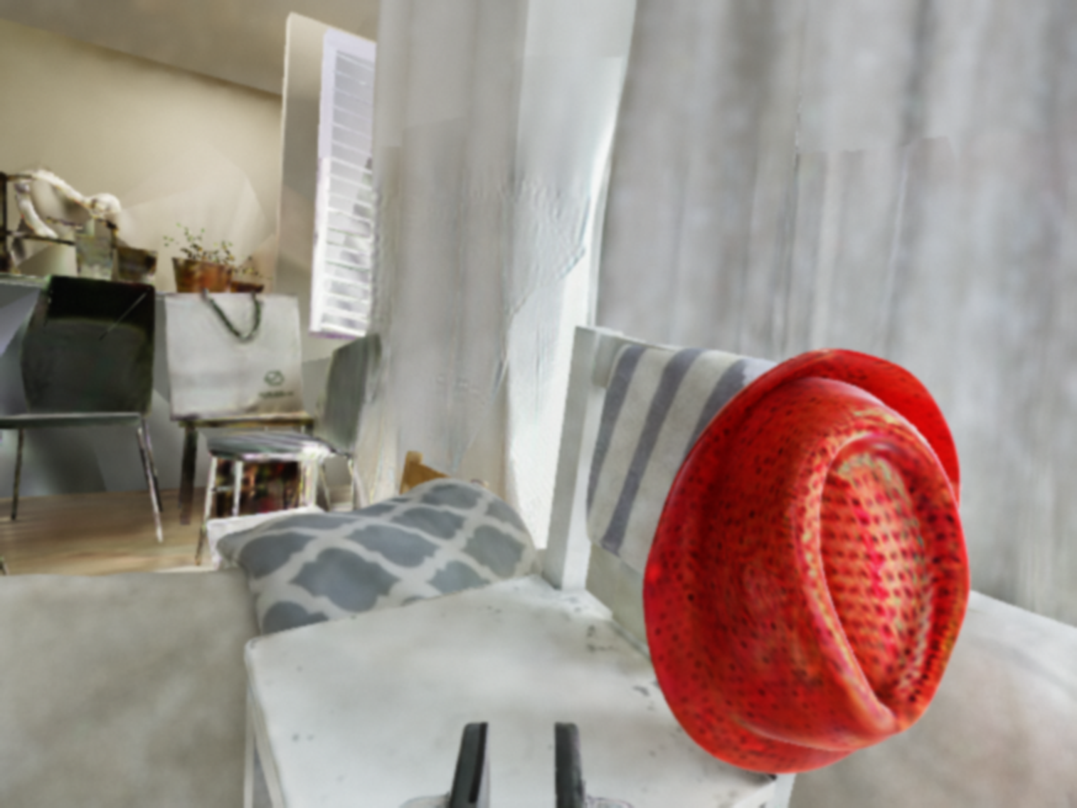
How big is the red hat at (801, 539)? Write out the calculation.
Physical span ~ 24.2 cm
Endpoints: (785, 362), (822, 767)
Span in pixels = sqrt((822 - 785)**2 + (767 - 362)**2) = 407 px
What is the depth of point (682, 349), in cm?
42.8
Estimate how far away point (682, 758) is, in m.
0.38
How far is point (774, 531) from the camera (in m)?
0.29
